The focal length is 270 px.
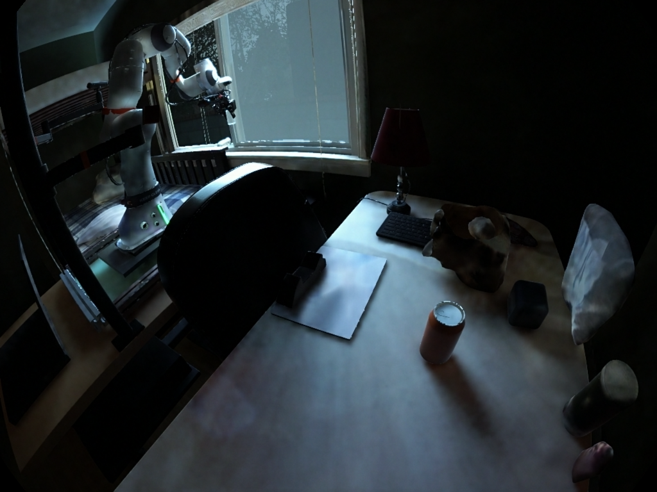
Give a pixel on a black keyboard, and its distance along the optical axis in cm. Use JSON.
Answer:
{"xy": [418, 229], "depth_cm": 80.5}

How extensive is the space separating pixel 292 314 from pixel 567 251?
1178 millimetres

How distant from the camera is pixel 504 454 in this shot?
277 millimetres

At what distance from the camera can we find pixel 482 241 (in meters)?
0.557

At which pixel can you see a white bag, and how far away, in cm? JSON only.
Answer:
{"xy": [604, 287], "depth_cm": 29.7}

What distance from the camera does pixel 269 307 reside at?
2.012 feet

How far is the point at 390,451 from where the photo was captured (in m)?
0.327

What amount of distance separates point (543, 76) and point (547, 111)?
13.0 cm

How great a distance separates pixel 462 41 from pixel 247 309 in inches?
42.46

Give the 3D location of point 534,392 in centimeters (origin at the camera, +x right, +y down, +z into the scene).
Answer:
(39.3, 27.9, 35.1)

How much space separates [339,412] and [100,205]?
88.75 inches

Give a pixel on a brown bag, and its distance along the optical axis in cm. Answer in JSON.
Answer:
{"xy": [465, 244], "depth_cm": 56.5}

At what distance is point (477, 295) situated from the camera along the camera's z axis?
582mm

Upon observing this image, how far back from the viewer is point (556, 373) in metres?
0.365

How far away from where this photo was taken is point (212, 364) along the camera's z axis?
49.88 inches

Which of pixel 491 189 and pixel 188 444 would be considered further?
pixel 491 189

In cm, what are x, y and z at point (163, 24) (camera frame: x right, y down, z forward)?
(-50.3, -67.9, 50.9)

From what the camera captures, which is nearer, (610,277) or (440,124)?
(610,277)

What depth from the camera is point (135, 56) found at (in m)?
0.492

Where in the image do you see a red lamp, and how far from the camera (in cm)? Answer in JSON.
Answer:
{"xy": [398, 131], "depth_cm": 71.9}

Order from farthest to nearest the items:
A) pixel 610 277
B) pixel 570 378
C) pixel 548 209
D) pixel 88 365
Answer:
1. pixel 548 209
2. pixel 88 365
3. pixel 570 378
4. pixel 610 277
